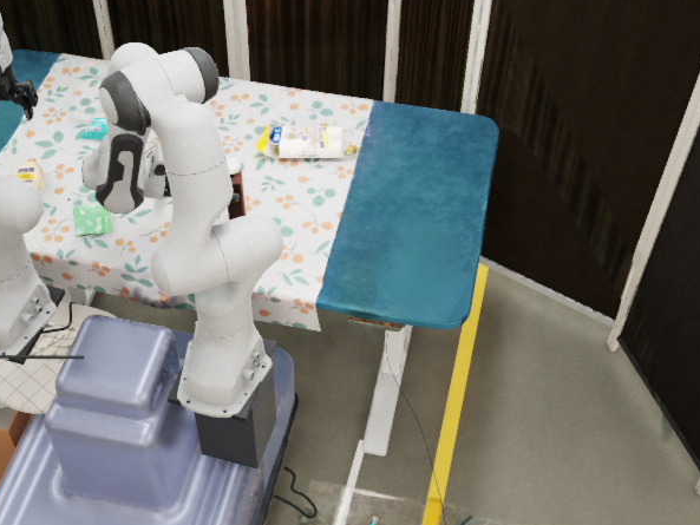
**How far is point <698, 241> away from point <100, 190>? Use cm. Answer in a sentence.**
The distance separating point <698, 241> and point <100, 190> is roughly 145 cm.

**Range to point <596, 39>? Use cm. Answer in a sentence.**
The z-distance from the camera to point <596, 39> is 245 cm.

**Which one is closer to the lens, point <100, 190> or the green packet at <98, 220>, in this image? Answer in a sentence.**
In the comparison between point <100, 190> and the green packet at <98, 220>, the closer to the camera is point <100, 190>.

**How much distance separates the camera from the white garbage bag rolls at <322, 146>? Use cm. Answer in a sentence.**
The distance from the camera to the white garbage bag rolls at <322, 146> comes out to 254 cm.

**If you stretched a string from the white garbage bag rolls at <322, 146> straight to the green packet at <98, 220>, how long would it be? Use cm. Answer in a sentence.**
Between the white garbage bag rolls at <322, 146> and the green packet at <98, 220>, the distance is 58 cm.

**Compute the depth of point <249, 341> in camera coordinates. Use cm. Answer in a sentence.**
The distance between the lens and point <249, 341> is 208 cm.

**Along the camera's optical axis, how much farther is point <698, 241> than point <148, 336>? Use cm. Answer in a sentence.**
With point <148, 336> set to zero depth, point <698, 241> sits at 36 cm.

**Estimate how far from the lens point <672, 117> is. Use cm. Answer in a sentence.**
From the viewpoint of this photo, point <672, 117> is 248 cm away.

